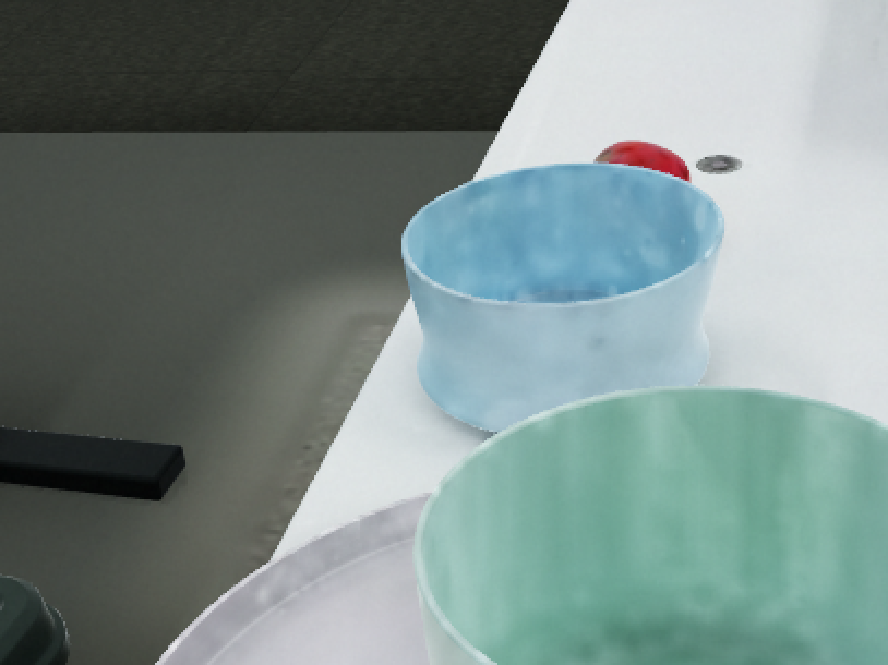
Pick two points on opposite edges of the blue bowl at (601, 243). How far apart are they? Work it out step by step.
Real size ≈ 10.2 cm
Opposite edges: (416, 312), (715, 274)
Size in pixels = √((715 - 416)² + (312 - 274)²) = 301 px
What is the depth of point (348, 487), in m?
0.544
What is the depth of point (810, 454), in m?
0.394
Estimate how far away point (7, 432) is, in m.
1.681
